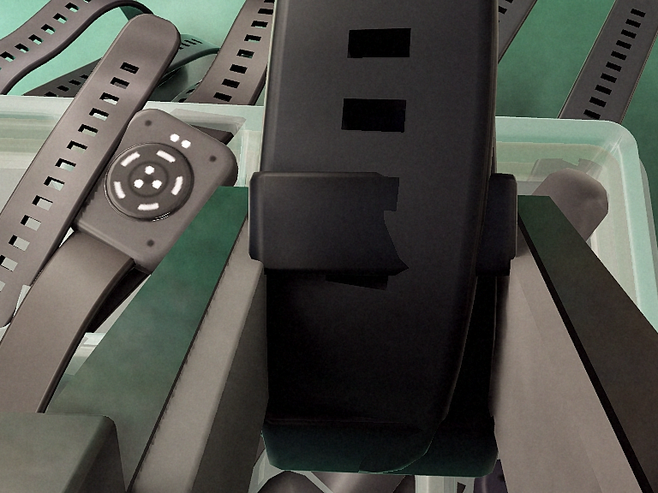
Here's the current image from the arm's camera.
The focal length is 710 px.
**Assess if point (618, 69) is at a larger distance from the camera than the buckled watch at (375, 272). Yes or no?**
Yes.

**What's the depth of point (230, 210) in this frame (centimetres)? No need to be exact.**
7 centimetres.

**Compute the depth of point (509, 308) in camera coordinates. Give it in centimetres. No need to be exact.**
6 centimetres.

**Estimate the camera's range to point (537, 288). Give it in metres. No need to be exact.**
0.05 metres.

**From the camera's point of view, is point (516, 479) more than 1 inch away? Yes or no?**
Yes.

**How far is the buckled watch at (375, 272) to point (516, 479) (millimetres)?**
19 millimetres.

